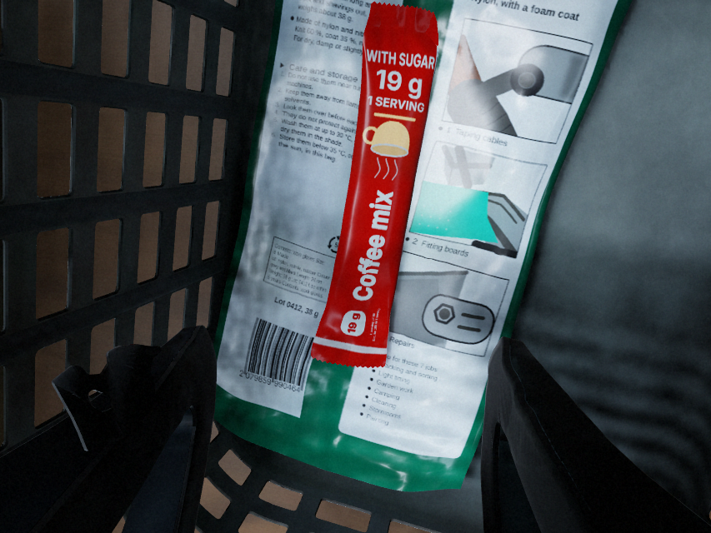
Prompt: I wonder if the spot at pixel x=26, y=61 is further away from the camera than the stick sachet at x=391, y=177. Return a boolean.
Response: False

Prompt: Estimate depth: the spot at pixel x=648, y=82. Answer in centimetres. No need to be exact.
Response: It's roughly 22 cm from the lens.

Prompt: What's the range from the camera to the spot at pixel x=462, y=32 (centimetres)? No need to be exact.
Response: Depth: 22 cm.

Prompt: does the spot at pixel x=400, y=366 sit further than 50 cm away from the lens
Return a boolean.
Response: False

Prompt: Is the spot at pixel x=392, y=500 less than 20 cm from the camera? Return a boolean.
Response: False

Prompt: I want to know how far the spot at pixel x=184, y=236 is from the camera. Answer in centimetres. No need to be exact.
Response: Roughly 31 cm.

